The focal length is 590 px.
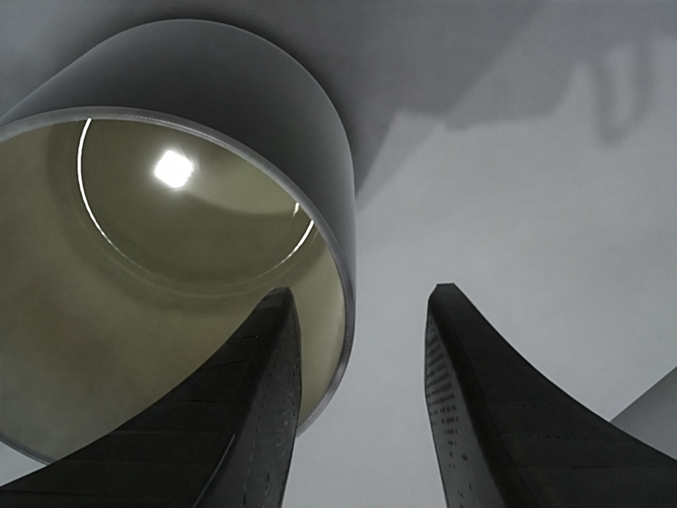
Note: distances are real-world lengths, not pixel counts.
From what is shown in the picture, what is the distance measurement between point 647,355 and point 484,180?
0.345ft

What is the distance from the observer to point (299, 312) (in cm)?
17.2

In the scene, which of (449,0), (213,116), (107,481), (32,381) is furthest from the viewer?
(449,0)

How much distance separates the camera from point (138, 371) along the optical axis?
0.531 feet

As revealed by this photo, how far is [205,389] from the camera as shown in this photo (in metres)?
0.080

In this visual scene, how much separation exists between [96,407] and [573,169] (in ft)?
0.530

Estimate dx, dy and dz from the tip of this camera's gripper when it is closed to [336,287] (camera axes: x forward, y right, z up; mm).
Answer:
(30, -5, 6)

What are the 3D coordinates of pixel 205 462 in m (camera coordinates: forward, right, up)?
(0.062, -0.014, -0.022)

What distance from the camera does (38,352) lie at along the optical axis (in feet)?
0.471

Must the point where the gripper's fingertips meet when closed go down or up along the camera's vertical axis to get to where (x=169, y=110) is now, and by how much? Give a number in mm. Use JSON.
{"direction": "up", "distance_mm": 38}

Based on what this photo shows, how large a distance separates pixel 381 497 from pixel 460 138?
0.162 metres

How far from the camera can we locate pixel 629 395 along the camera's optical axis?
0.244 m

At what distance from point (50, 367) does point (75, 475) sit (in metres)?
0.095

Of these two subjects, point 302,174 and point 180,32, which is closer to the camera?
point 302,174

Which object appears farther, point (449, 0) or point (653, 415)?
point (653, 415)

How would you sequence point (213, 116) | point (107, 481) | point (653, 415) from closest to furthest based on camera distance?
point (107, 481), point (213, 116), point (653, 415)

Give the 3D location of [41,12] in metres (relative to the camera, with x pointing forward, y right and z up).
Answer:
(0.168, -0.084, 0.068)

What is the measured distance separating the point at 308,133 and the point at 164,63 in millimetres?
32

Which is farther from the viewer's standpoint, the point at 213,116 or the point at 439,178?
the point at 439,178

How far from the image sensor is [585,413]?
71mm

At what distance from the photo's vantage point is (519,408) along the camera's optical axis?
0.239ft

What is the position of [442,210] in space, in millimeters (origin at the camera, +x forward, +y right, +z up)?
(203, 36, 15)

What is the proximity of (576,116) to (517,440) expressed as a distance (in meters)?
0.152

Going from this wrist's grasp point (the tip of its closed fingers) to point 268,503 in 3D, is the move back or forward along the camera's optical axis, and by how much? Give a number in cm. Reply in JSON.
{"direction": "back", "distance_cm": 3.1}

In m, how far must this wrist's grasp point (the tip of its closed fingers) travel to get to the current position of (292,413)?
0.023

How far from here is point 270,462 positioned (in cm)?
9.0

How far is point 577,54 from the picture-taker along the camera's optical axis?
0.182 meters
